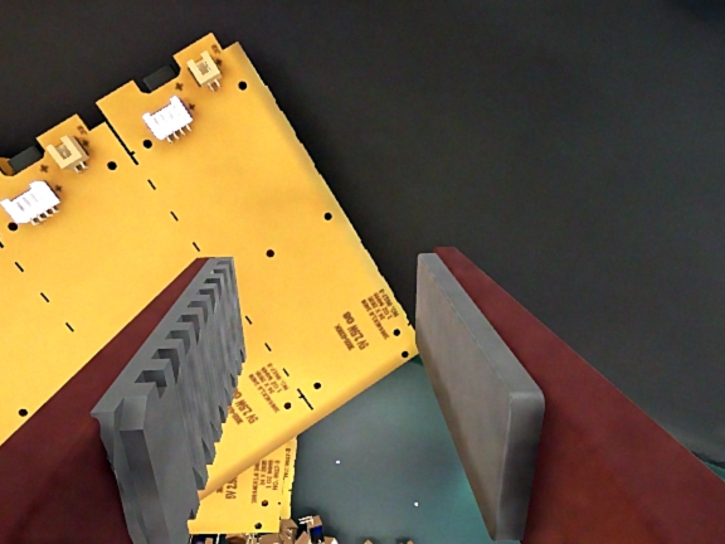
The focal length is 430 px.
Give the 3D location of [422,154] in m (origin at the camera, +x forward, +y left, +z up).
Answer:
(0.151, -0.021, 0.041)

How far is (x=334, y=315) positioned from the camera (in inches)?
5.11

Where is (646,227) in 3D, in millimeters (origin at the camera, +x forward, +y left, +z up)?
(172, -110, 17)

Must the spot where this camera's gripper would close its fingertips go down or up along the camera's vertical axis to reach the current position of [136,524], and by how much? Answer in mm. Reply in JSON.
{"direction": "down", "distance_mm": 17}

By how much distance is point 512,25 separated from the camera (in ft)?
0.499

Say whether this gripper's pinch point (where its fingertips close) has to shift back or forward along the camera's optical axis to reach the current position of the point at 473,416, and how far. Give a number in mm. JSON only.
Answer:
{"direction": "back", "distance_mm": 29}

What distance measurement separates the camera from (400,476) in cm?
15.7

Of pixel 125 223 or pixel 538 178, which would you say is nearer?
pixel 125 223

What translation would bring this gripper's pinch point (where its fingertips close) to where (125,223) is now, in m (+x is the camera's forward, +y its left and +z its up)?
(0.035, 0.058, 0.019)

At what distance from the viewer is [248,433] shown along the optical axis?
0.130 metres

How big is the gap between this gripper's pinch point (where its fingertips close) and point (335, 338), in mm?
55

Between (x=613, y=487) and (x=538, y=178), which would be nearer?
(x=613, y=487)

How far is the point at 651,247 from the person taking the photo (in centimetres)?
17.4

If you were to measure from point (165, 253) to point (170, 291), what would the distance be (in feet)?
0.210

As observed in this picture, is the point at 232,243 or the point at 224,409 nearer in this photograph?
the point at 224,409

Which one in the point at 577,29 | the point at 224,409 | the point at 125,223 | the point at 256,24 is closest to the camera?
the point at 224,409

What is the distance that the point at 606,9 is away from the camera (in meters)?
0.158

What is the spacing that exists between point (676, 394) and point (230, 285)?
0.196m

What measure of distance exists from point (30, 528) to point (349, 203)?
0.129 m

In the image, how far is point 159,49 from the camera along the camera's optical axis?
0.130 metres

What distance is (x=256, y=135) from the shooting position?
11.7 cm

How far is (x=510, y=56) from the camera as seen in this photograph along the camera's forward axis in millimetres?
153

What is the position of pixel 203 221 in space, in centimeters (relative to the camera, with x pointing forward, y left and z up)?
(11.7, 4.5, 1.4)

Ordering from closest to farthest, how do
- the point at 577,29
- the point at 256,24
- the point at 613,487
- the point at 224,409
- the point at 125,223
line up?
1. the point at 613,487
2. the point at 224,409
3. the point at 125,223
4. the point at 256,24
5. the point at 577,29

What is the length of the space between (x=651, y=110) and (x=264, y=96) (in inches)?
5.70

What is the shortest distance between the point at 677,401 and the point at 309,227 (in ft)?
0.562

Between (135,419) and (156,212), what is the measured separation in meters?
0.091
